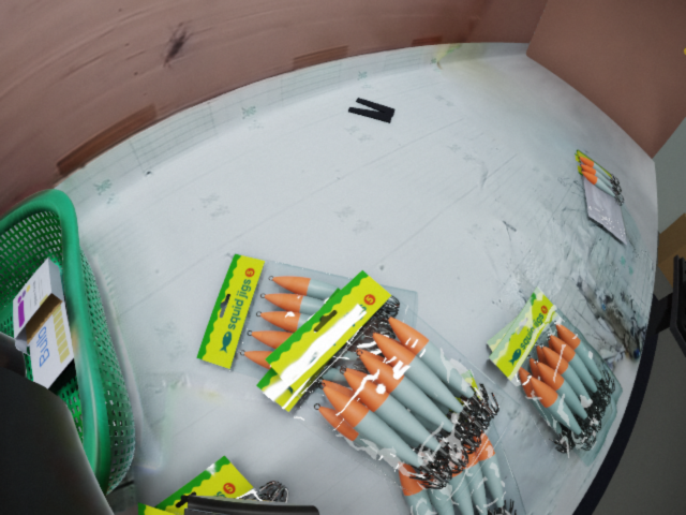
please estimate depth for the bagged jig pack located at (585, 410)
A. 179 millimeters B. 390 millimeters

A.

The point at (147, 381) is it farther from camera than the green plastic basket located at (87, 353)?
A. Yes B. No

A.

Is the point at (526, 457) nearer the camera than the point at (450, 57), or is it the reverse?
A. the point at (526, 457) B. the point at (450, 57)

A.

In terms of distance from the camera, does the point at (588, 58) exceed the point at (325, 158)?
A. Yes B. No

A.

How far is the point at (588, 58) to the point at (85, 180)?
A. 438 millimeters B. 742 millimeters C. 1258 millimeters

C.

For this image, determine the depth of the point at (382, 182).
A. 324 millimeters B. 526 millimeters

A.

Estimate the distance that separates the green plastic basket located at (87, 353) and the bagged jig pack located at (585, 410).
A. 780 millimeters B. 368 millimeters

B.

